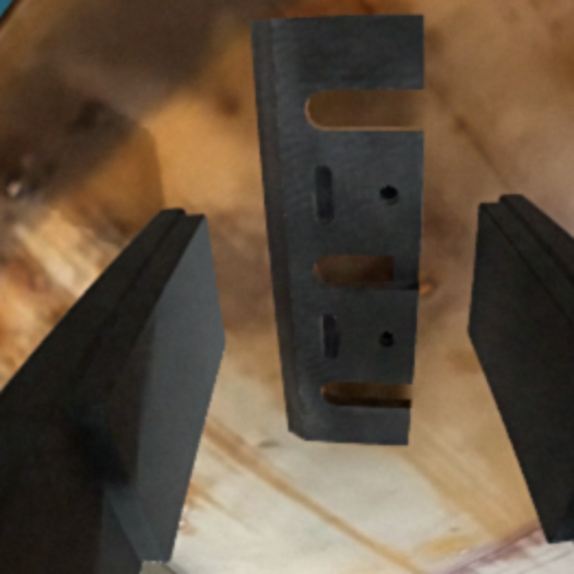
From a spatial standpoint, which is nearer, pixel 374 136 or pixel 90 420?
pixel 90 420

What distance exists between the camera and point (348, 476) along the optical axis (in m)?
0.122

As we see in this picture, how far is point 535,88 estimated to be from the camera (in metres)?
0.075

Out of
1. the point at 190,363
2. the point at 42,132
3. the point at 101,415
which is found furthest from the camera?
the point at 42,132

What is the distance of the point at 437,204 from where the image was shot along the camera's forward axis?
0.087 meters

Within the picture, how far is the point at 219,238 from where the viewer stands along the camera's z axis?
9.2cm

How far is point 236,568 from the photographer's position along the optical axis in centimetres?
14.7

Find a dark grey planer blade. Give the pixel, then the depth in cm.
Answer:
(339, 171), 8.0 cm

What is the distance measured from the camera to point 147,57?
7.7cm

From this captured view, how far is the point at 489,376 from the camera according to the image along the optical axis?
67mm

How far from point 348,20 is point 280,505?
114 millimetres

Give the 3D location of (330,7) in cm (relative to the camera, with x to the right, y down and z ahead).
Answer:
(0.6, -4.3, 7.2)

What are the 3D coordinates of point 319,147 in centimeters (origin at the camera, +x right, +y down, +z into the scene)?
(0.5, -2.2, 7.8)

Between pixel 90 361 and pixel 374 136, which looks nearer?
pixel 90 361

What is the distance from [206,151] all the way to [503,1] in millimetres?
55

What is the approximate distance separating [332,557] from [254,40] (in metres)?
0.138

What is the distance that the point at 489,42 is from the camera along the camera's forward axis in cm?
7.2

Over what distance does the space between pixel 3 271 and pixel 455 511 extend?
0.126 metres
